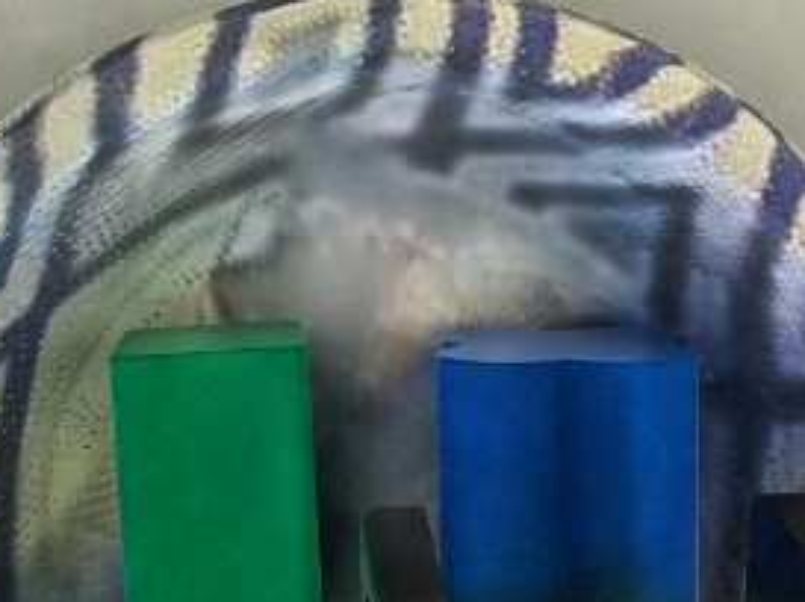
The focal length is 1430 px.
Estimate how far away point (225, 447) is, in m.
0.19
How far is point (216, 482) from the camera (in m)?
0.19
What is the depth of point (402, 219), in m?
0.21
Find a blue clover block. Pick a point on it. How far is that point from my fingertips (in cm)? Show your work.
Where the fingertips would meet: pixel (582, 567), depth: about 17.0 cm
Blue clover block: pixel (600, 509), depth: about 19.0 cm
Forward = object depth - fingertip depth = 19.0 - 17.0 = 2.0 cm
Right of the fingertips: about 0.6 cm
Down from the fingertips: about -0.4 cm
Total distance = sqrt(forward^2 + right^2 + down^2) = sqrt(2.0^2 + 0.6^2 + (-0.4)^2) = 2.1 cm
